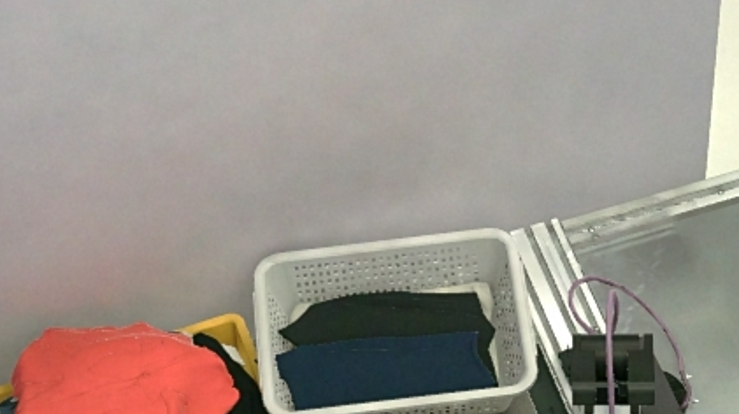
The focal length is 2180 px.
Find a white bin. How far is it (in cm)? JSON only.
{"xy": [269, 295], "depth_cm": 288.9}
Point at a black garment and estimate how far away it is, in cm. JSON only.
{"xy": [401, 311], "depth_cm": 288.7}
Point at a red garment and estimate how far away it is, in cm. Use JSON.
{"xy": [83, 395], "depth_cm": 273.1}
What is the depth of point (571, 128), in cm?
288.2
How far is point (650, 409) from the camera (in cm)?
282.8
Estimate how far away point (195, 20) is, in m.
2.525
